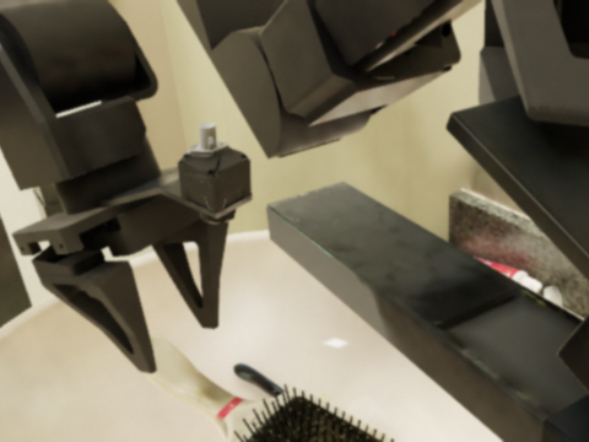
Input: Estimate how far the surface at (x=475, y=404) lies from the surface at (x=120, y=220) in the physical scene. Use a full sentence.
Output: As the crow flies, the surface at (x=120, y=220) to the surface at (x=475, y=404) is 23 cm.
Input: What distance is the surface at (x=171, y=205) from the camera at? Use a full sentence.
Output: From where the picture was taken, the surface at (x=171, y=205) is about 35 cm away.
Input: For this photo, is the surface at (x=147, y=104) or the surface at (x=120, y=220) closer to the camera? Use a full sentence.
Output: Comparing how far the surface at (x=147, y=104) and the surface at (x=120, y=220) are from the camera, the nearer is the surface at (x=120, y=220).
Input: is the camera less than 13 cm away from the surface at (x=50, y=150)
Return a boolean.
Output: False
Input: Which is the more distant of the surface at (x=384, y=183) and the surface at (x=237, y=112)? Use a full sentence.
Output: Comparing the surface at (x=237, y=112) and the surface at (x=384, y=183), the more distant object is the surface at (x=237, y=112).
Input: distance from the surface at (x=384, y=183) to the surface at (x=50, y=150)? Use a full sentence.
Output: The segment joining the surface at (x=384, y=183) and the surface at (x=50, y=150) has a length of 60 cm.
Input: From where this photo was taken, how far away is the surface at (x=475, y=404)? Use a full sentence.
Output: The surface at (x=475, y=404) lies at roughly 14 cm from the camera.
